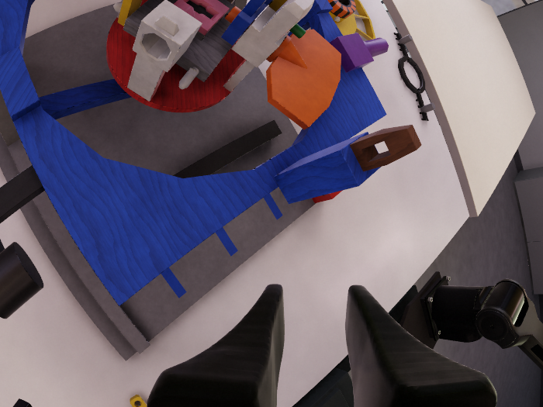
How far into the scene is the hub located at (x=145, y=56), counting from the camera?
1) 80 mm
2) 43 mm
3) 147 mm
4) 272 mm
3
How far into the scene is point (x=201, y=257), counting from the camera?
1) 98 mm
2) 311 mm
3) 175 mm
2
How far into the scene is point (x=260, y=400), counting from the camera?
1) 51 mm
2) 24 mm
1
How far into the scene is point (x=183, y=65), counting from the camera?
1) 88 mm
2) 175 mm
2
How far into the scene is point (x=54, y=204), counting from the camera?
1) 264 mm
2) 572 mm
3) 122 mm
3
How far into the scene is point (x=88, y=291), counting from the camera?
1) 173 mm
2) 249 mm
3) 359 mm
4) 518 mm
2
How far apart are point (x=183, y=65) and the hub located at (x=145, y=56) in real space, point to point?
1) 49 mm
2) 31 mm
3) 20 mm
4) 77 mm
2
